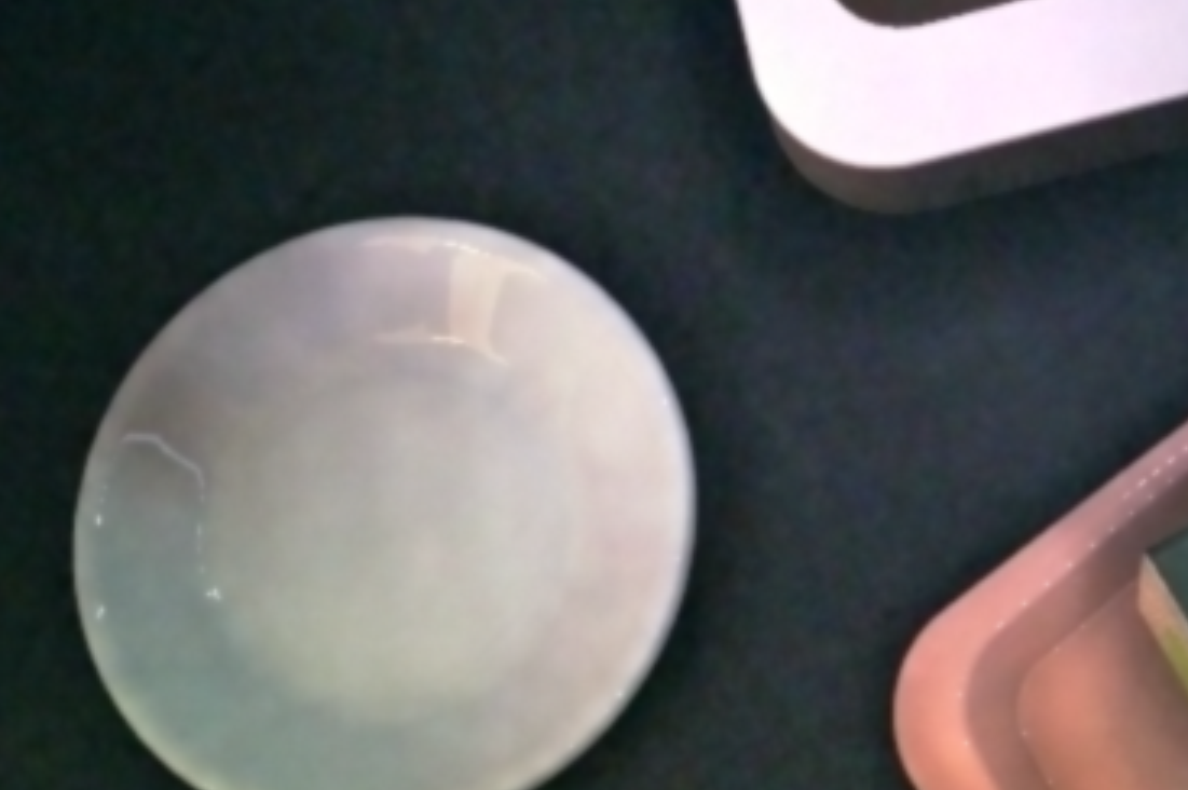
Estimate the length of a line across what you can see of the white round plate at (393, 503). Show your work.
Physical size ≈ 9.9 cm
Edge pixels: (74, 527), (695, 527)
Apparent size = 695 - 74 = 621 px
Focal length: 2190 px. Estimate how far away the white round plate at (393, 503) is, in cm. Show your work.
Depth = focal length * physical size / apparent size = 2190 * 9.9 / 621 = 34.9 cm
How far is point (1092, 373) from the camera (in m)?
0.344
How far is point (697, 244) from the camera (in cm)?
35.8
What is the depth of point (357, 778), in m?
0.333
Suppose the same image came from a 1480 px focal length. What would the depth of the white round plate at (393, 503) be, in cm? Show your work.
Depth = focal length * physical size / apparent size = 1480 * 9.9 / 621 = 23.6 cm
